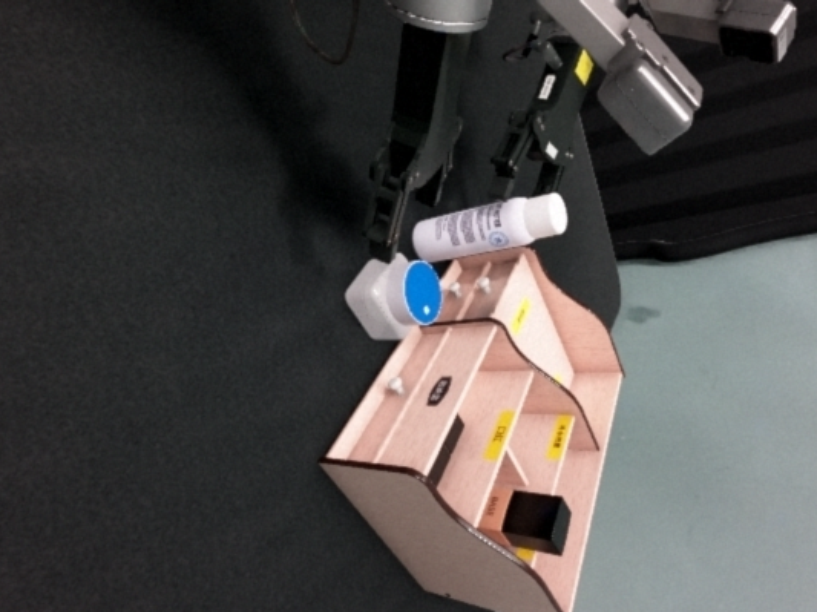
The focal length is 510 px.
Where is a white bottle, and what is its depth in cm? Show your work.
Position in the image: (456, 233)
Edges: (467, 210), (475, 254)
Apparent size = sqrt((475 - 467)**2 + (254 - 210)**2) = 45 px
Actual size ~ 4.3 cm
Distance = focal length * actual size / apparent size = 510 * 4.3 / 45 = 48.7 cm
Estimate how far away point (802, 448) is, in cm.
63.6
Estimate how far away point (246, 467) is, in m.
0.342
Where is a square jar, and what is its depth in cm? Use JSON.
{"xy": [364, 289], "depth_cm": 41.7}
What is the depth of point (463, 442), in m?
0.432
